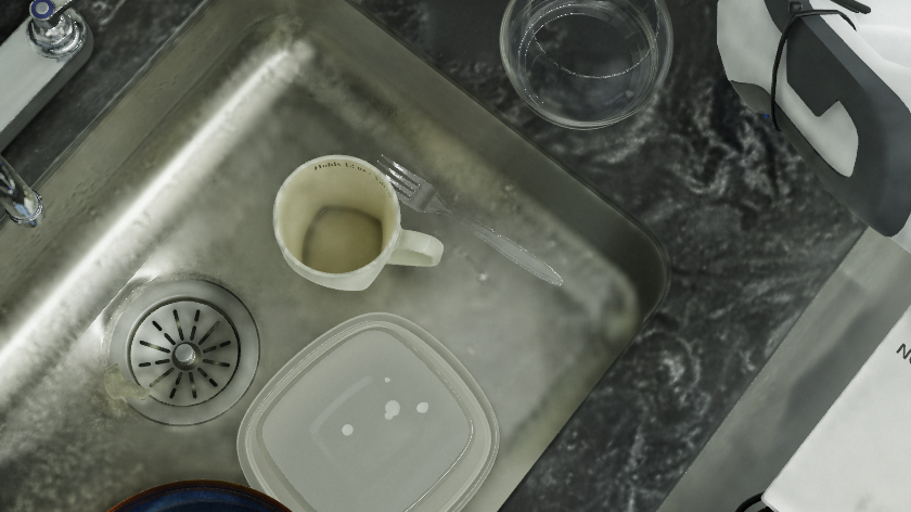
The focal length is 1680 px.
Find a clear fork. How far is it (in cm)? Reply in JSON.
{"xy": [425, 196], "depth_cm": 134.8}
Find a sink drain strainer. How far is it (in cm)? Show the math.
Position in the image: (194, 365)
Edge pixels: (130, 353), (238, 353)
Apparent span = 238 - 130 = 108 px
Physical span ≈ 8.3 cm
Depth = focal length · physical span / apparent span = 1680 · 8.3 / 108 = 129.1 cm
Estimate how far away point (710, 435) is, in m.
1.173
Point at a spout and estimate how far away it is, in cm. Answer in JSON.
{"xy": [31, 213], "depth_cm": 94.9}
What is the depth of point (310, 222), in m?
1.328
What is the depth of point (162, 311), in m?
1.317
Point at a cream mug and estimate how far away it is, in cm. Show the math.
Position in the image: (323, 203)
Edge pixels: (294, 170), (380, 271)
Apparent span = √((380 - 294)² + (271 - 170)²) = 133 px
Physical span ≈ 9.8 cm
Depth = focal length · physical span / apparent span = 1680 · 9.8 / 133 = 123.8 cm
